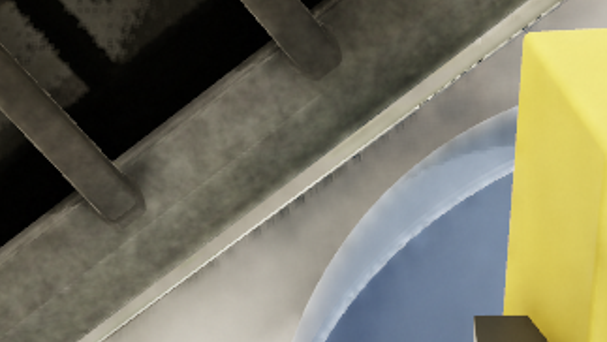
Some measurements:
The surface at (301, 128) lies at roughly 33.5 cm from the camera.
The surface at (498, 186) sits 37.8 cm from the camera.
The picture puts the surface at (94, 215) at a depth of 34.0 cm.
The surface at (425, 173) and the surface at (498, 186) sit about 5.4 cm from each other.
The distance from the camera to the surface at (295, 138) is 33.6 cm.
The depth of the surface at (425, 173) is 32.7 cm.
